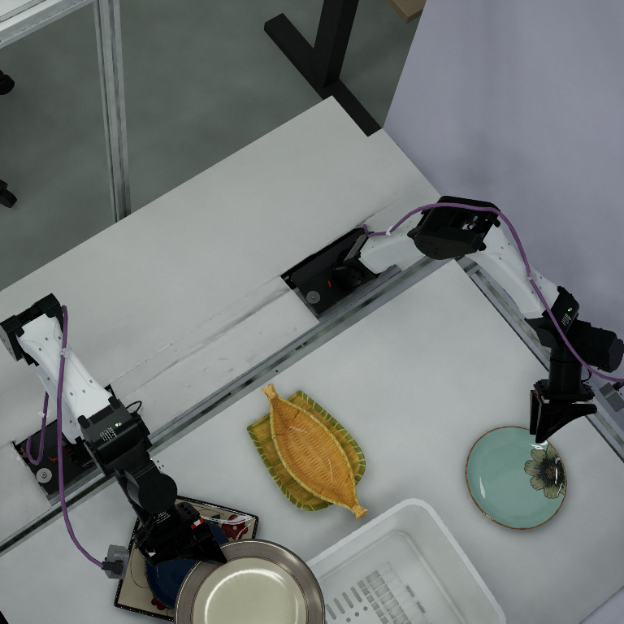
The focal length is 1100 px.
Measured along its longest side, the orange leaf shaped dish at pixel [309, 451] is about 0.30 metres.
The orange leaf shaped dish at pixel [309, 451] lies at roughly 2.05 metres from the camera.
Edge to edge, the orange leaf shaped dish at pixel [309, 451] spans 0.11 metres.
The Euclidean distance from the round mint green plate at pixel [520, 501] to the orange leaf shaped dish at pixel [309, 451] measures 0.41 metres.
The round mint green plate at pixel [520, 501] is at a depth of 2.08 metres.
